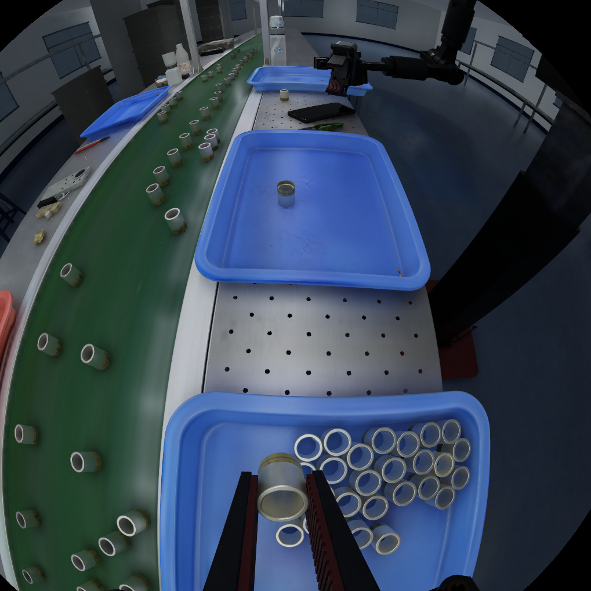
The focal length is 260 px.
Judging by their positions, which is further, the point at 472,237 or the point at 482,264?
the point at 472,237

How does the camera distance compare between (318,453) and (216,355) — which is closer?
(318,453)

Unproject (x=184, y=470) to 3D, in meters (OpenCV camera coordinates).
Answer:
(-0.090, 0.145, 0.166)

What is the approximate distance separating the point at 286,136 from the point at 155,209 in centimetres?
26.1

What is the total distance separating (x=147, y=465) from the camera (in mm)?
189

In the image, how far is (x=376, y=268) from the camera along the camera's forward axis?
0.298 metres

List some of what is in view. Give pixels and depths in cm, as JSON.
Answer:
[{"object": "sleeve", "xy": [287, 499], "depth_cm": 9.8}]

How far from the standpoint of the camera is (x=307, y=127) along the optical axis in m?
0.480

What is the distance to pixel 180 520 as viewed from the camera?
0.460ft

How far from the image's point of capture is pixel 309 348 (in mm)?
251

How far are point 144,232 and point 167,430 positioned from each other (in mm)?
292

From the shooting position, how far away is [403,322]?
0.268 meters

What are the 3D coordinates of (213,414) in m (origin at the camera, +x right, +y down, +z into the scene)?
(-0.068, 0.101, 0.194)

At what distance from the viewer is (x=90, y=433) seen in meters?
0.198

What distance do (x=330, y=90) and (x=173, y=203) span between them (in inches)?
12.19

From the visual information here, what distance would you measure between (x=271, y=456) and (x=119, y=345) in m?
0.242

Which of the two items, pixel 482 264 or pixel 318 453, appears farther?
pixel 482 264

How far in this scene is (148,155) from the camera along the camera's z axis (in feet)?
1.532
